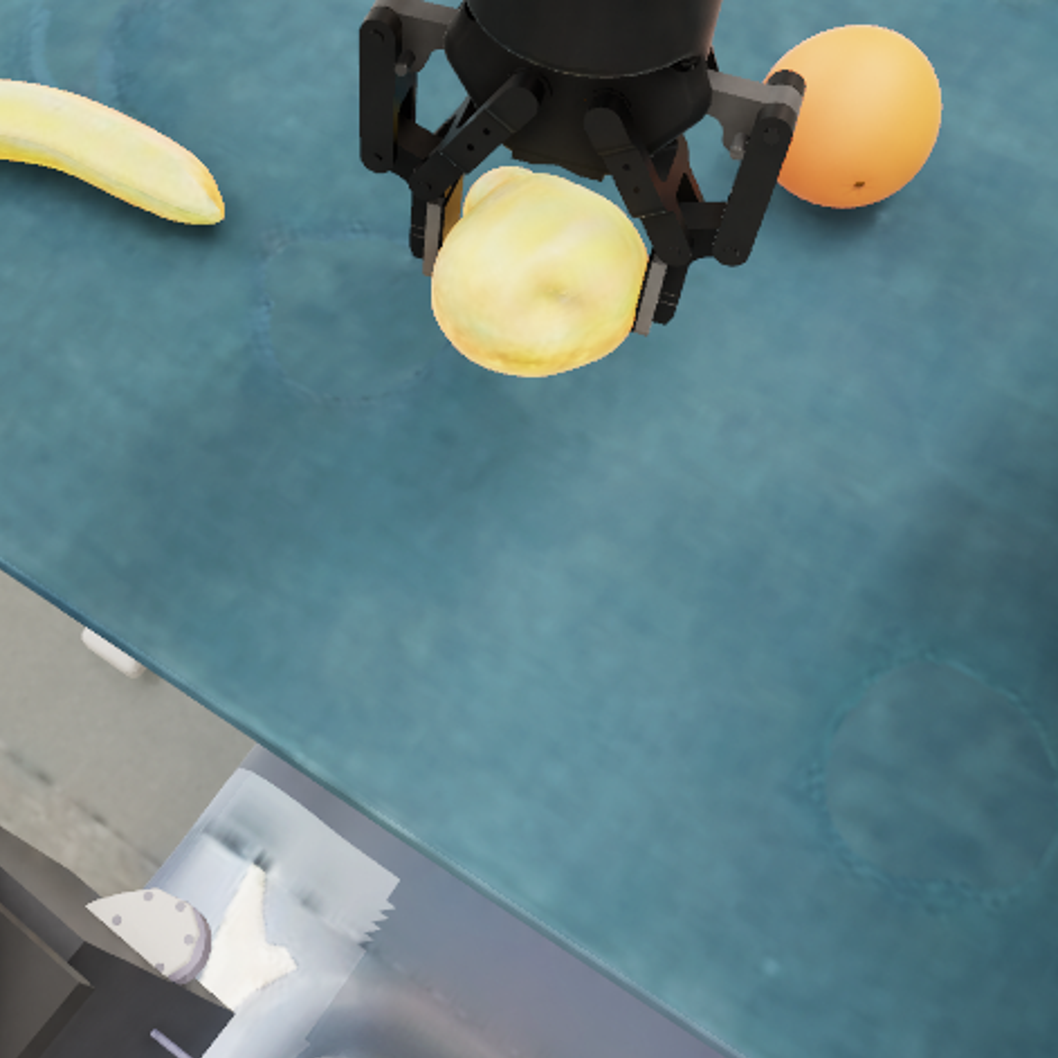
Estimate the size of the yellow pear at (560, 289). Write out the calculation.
Real size ≈ 7.2 cm
Endpoints: (447, 233), (631, 325)
Size in pixels = √((631 − 447)² + (325 − 233)²) = 206 px
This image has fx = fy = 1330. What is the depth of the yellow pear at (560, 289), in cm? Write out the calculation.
Depth = focal length × real size / size in pixels = 1330 × 7.2 / 206 = 46.5 cm
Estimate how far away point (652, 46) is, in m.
0.364
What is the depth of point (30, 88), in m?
0.622
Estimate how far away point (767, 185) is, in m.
0.408
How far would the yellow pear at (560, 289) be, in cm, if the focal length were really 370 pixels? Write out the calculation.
Depth = focal length × real size / size in pixels = 370 × 7.2 / 206 = 12.9 cm
